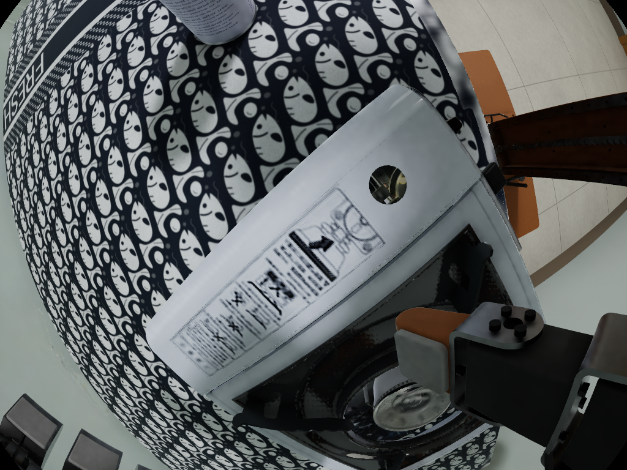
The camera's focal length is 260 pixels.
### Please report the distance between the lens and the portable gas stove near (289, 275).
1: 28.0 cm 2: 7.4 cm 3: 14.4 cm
3

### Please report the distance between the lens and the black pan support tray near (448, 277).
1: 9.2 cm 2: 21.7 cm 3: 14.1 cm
3

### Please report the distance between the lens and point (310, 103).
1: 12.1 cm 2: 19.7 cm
2

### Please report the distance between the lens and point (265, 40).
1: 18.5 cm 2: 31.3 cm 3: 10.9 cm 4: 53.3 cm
1

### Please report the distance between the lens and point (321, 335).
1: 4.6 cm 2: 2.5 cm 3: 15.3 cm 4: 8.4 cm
3

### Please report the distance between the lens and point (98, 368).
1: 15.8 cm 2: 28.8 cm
2

